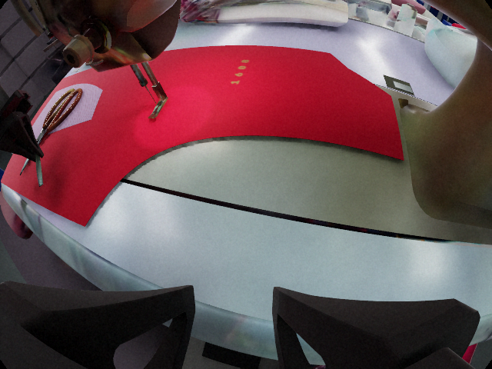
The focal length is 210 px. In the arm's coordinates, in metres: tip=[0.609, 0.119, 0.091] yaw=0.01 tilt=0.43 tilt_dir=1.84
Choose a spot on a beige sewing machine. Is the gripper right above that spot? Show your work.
Beige sewing machine: pixel (445, 154)
Going straight down, the gripper lands at: (248, 290)
Error right in the image ~ 0.194 m
Error up in the image ~ 0.094 m
Image right, in the arm's axes = (cos(yaw), sin(yaw)) = (cos(0.01), sin(0.01)) = (1.000, 0.010)
Image up, in the arm's axes = (-sin(yaw), cos(yaw)) = (-0.010, 1.000)
Move = error right * image right + error up * image up = 0.194 * (1.000, 0.010) + 0.094 * (-0.010, 1.000) = (0.193, 0.096) m
Target = tip + move = (0.609, 0.119) + (0.193, 0.096) = (0.802, 0.215) m
Distance to move = sqrt(0.193**2 + 0.096**2) = 0.216 m
Lined up (within 0.02 m)? 0.216 >= 0.02, so no
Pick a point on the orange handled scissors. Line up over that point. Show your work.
Orange handled scissors: pixel (55, 118)
Going straight down, the gripper lands at: (248, 290)
Error right in the image ~ -0.375 m
Error up in the image ~ 0.243 m
Image right, in the arm's axes = (cos(yaw), sin(yaw)) = (cos(0.01), sin(0.01)) = (1.000, 0.010)
Image up, in the arm's axes = (-sin(yaw), cos(yaw)) = (-0.010, 1.000)
Move = error right * image right + error up * image up = -0.375 * (1.000, 0.010) + 0.243 * (-0.010, 1.000) = (-0.377, 0.239) m
Target = tip + move = (0.609, 0.119) + (-0.377, 0.239) = (0.232, 0.358) m
Distance to move = sqrt((-0.377)**2 + 0.239**2) = 0.446 m
Lined up already (within 0.02 m)? 0.446 >= 0.02, so no
